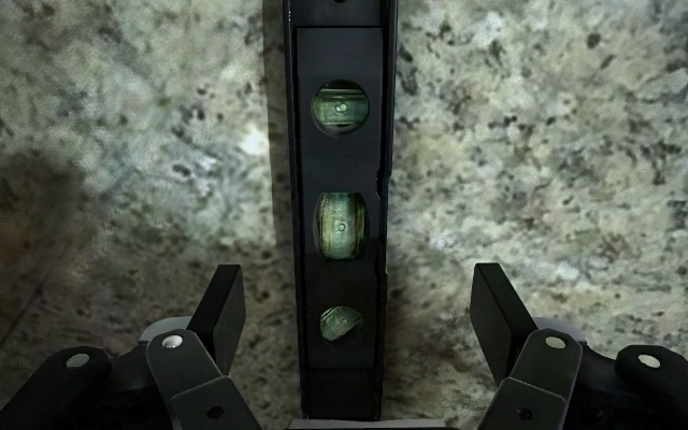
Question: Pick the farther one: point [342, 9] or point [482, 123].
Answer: Point [482, 123]

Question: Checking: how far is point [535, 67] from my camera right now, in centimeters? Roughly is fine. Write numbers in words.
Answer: Eighteen centimetres

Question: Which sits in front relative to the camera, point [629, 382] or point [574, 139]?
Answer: Point [629, 382]

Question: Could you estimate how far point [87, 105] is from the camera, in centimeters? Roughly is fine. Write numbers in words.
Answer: Eighteen centimetres

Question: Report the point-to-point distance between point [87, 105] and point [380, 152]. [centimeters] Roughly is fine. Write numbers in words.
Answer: Eleven centimetres

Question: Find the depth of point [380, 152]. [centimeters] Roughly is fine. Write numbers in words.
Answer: Eighteen centimetres

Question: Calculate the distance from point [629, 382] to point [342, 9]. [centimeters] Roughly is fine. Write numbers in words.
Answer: Fourteen centimetres

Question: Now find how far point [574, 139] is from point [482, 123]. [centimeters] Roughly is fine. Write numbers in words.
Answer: Four centimetres

